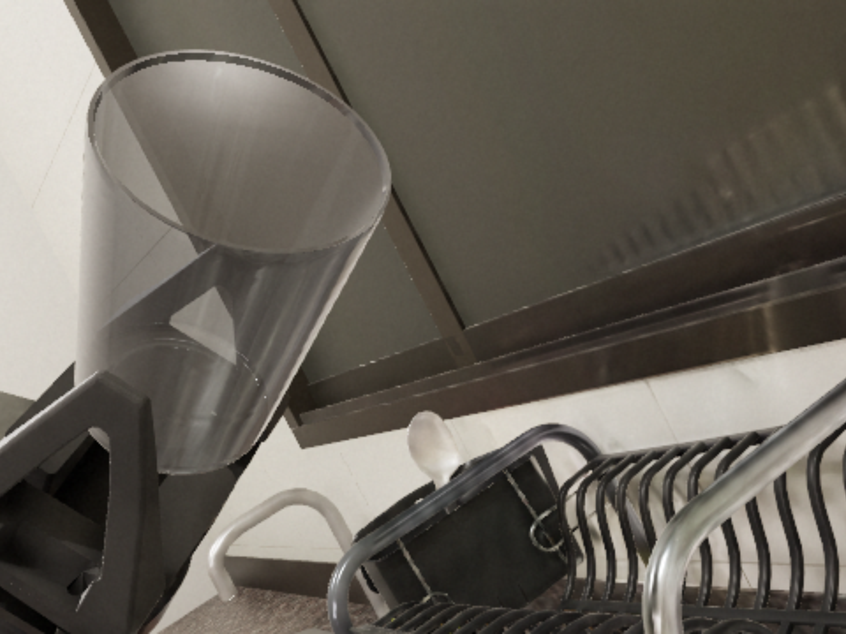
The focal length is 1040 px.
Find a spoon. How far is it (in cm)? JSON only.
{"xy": [445, 455], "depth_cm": 89.9}
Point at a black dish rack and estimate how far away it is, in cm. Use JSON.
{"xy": [524, 509], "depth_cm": 87.8}
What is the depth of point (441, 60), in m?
0.924
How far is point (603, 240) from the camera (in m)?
0.859
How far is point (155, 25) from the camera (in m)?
1.370
